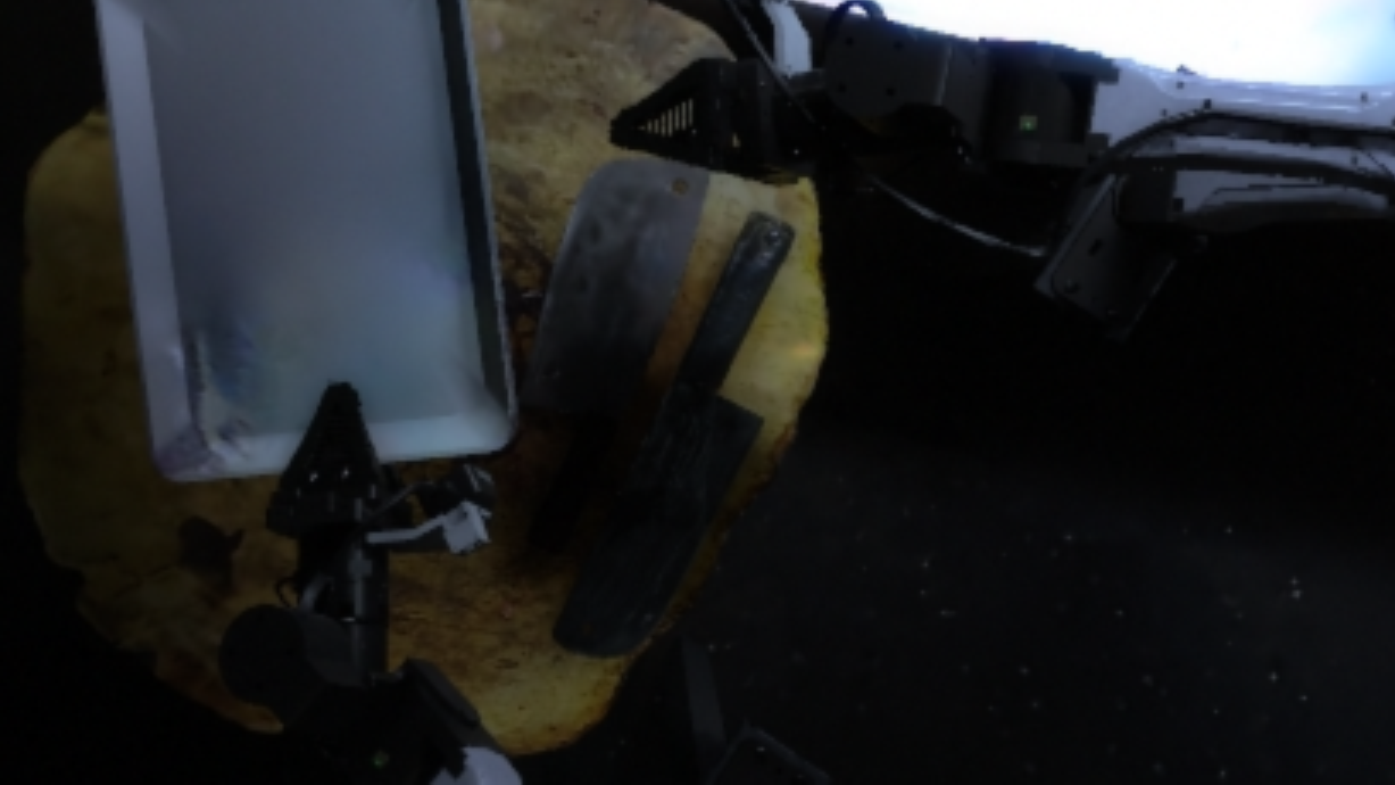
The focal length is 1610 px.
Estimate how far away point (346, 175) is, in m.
1.052
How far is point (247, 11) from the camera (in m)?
1.065
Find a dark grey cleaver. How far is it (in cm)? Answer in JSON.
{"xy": [683, 462], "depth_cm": 126.5}
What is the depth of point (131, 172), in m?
1.073
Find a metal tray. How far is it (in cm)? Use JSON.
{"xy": [312, 162], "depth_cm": 105.7}
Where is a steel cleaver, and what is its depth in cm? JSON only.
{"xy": [598, 264], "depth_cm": 128.0}
